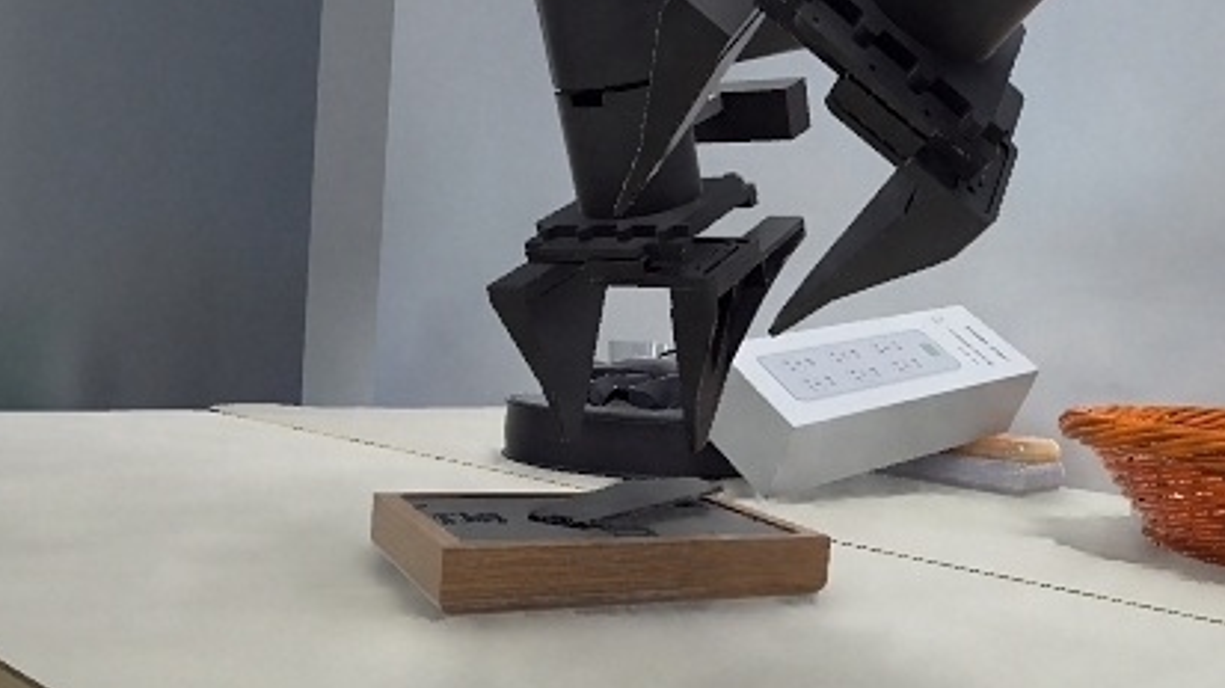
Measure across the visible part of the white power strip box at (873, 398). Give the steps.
Physical size ≈ 11.2 cm
Edges: (852, 323), (892, 465)
Apparent size = √((892 - 852)² + (465 - 323)²) = 148 px
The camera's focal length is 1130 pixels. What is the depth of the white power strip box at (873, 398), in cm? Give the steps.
Depth = focal length · physical size / apparent size = 1130 · 11.2 / 148 = 85.5 cm
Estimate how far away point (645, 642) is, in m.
0.410
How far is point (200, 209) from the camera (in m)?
1.957
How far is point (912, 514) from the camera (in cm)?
76.0
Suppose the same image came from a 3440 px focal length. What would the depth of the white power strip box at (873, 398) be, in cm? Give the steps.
Depth = focal length · physical size / apparent size = 3440 · 11.2 / 148 = 260.3 cm
